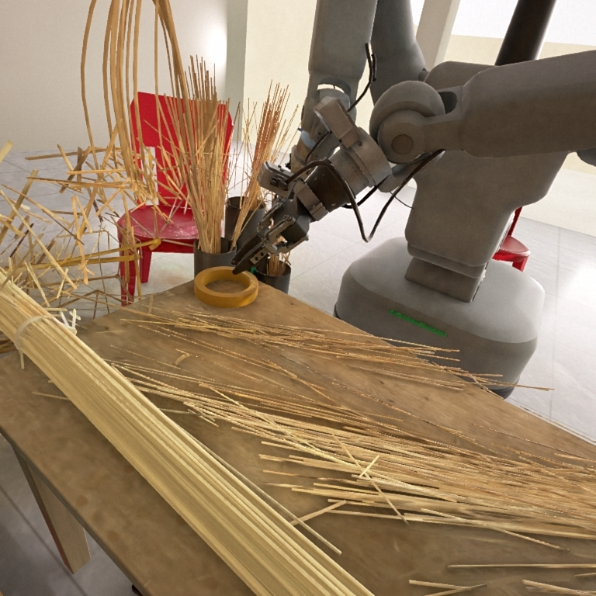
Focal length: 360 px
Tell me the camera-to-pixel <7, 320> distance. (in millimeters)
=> 422
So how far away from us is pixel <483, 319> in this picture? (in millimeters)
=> 951
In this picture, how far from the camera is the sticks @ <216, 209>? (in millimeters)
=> 881
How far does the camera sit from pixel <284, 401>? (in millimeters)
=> 408
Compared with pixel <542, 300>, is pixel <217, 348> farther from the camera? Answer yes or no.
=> no
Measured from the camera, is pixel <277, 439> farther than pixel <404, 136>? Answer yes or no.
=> no
